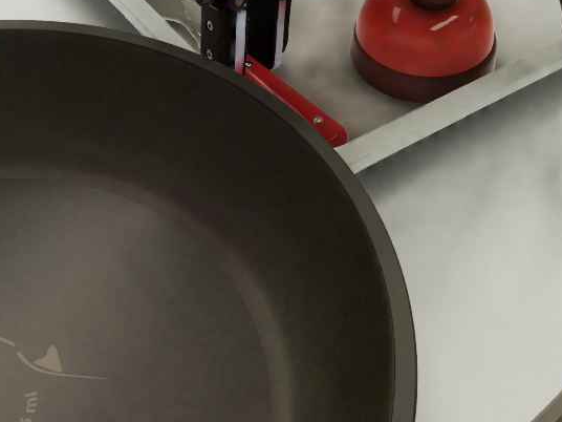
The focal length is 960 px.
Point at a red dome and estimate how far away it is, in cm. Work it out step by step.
Location: (417, 46)
Endpoints: (353, 67), (487, 2)
Size in the image = √((487 − 353)² + (67 − 2)²) = 149 px
Real size ≈ 7.0 cm
Depth = focal length × real size ÷ size in the image = 960 × 7.0 ÷ 149 = 45.1 cm
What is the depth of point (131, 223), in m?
0.40
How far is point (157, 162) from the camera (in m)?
0.42
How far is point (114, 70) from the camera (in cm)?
41.5
